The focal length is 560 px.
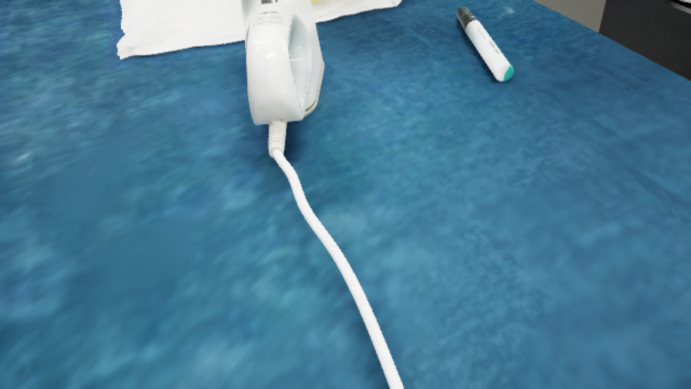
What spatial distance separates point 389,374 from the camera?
25.9 centimetres

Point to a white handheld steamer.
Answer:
(283,34)

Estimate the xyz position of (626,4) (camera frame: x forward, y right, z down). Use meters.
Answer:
(0.645, 0.325, -0.219)

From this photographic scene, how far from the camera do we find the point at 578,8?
2294 millimetres

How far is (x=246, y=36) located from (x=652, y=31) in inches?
17.95

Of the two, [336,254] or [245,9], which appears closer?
[336,254]

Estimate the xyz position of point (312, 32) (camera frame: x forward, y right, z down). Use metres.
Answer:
(0.494, -0.029, -0.143)

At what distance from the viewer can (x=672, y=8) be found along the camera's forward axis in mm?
592

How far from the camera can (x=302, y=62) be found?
471 mm

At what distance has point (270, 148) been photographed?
364 millimetres

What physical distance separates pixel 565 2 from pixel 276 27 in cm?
228.7

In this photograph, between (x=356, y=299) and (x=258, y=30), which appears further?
(x=258, y=30)

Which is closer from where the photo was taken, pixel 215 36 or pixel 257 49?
pixel 257 49

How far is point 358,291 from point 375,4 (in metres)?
0.443

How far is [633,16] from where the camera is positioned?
0.642m

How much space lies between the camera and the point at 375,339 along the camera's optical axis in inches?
10.68

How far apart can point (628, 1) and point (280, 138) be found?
0.493 m

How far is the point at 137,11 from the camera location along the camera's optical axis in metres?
0.680
